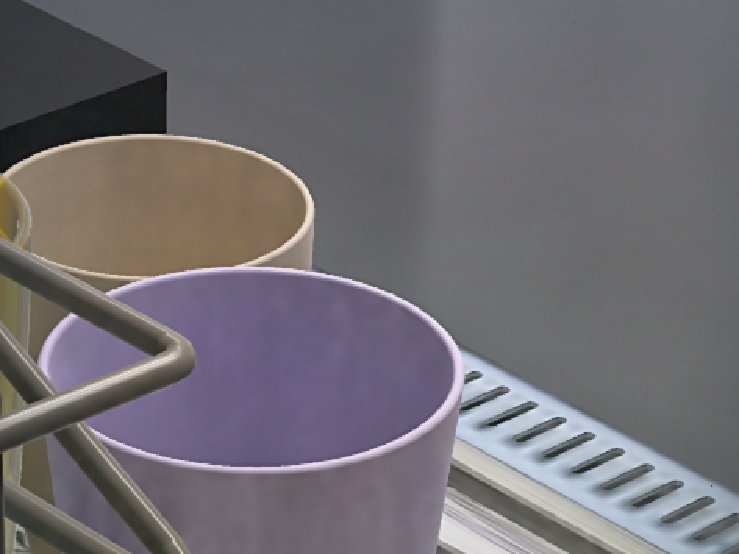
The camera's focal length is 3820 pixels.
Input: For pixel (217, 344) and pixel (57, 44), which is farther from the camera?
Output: pixel (57, 44)
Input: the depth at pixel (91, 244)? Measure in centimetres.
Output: 94.4
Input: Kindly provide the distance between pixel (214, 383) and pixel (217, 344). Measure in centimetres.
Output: 0.9
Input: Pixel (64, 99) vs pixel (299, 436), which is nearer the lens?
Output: pixel (299, 436)
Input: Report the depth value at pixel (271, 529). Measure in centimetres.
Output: 75.6
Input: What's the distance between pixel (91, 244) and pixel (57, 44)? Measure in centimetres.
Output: 25.3
